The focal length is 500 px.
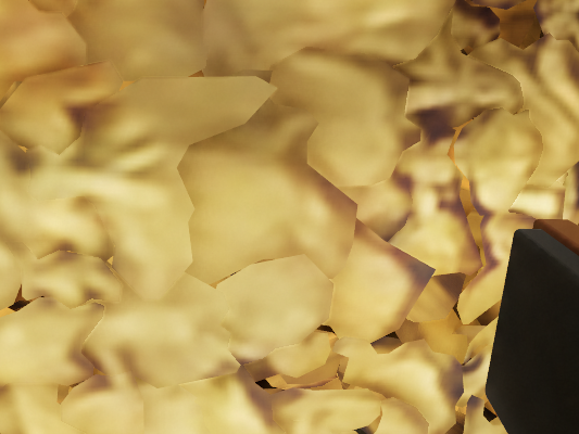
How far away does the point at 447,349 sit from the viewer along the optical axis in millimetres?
176

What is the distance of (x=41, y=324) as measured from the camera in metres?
0.110

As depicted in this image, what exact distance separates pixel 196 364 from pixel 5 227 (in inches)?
2.07

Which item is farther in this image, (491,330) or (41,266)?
(491,330)

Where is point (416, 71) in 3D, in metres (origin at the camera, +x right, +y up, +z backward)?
(0.035, 0.041, -0.139)

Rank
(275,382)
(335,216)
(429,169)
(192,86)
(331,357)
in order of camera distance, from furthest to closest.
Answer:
(275,382), (331,357), (429,169), (335,216), (192,86)

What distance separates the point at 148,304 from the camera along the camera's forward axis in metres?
0.119

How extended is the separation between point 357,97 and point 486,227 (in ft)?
0.183

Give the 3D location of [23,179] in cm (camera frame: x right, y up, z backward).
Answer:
(-5.6, 0.8, -10.6)

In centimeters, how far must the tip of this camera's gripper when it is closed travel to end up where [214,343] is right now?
5.8

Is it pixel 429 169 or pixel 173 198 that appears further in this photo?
pixel 429 169

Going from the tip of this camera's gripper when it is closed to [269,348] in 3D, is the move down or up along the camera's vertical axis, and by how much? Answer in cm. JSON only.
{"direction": "down", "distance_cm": 2.1}

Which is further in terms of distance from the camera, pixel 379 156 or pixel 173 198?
pixel 379 156

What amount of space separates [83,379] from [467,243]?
114 millimetres

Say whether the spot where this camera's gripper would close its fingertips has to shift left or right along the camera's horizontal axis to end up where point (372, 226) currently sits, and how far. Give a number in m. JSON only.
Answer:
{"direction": "right", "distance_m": 0.031}

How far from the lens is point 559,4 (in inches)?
5.67

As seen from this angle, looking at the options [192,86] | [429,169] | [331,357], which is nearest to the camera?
[192,86]

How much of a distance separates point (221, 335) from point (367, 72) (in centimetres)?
7.7

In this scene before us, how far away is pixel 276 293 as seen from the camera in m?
0.121

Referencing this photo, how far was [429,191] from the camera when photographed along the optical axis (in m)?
0.150

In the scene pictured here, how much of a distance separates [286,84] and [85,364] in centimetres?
8.6

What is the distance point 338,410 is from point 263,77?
0.089 meters

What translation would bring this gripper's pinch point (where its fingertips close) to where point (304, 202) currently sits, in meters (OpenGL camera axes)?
(0.010, 0.016, -0.051)

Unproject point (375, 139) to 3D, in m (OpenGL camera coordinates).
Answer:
(0.023, 0.021, -0.134)

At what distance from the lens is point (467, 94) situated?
0.469 feet

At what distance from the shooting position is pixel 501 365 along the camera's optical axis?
0.065 m

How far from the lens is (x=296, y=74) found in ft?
0.436
